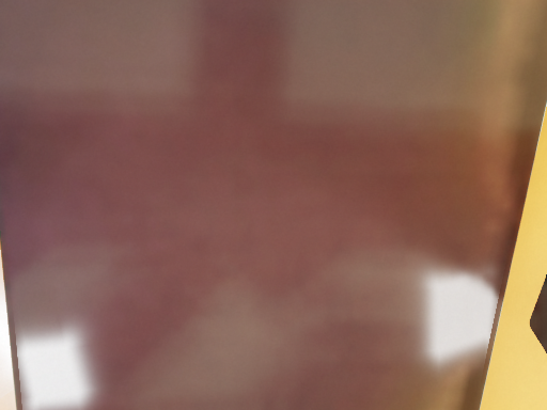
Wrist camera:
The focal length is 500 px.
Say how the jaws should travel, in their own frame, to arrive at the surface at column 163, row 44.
left: 1.2 cm, then up: 2.3 cm, then forward: 0.7 cm
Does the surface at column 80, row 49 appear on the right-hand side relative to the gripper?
no
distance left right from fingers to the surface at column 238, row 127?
left: 0.3 cm
